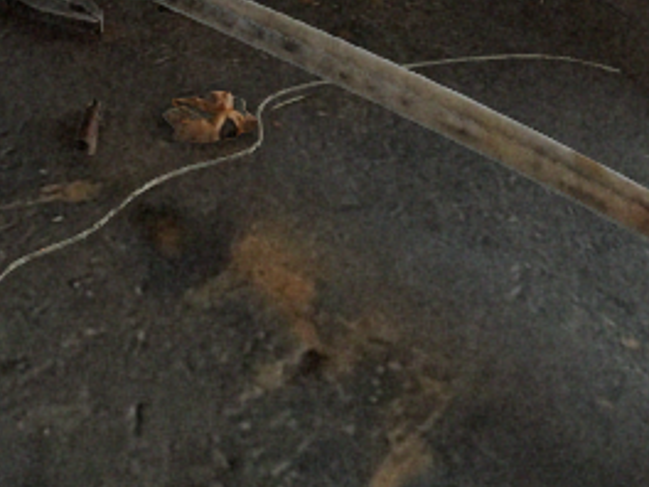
So how far away from us is the long metal rod seen at (512, 146) in this picture in cm? about 21.4 centimetres
Tell me the distance from the viewpoint to the crumpled orange-brown scrap seen at (202, 126). Answer in cm. about 27.9 centimetres
The surface at (623, 180) or the surface at (640, 62): which one is farther away from the camera? the surface at (640, 62)
What depth does the camera see the surface at (281, 33) at in cm? about 23.1 centimetres
how far between the long metal rod seen at (512, 146) and the crumpled orange-brown scrap seen at (202, 126)
Answer in cm. about 12.4 centimetres
Checking: how far is the surface at (473, 131) from my camera right now in cm? about 21.7 centimetres
please estimate depth for the surface at (251, 8)
Answer in cm. about 23.5 centimetres
What's the distance between the surface at (623, 180) and the surface at (640, 62) in cm? about 20.3 centimetres
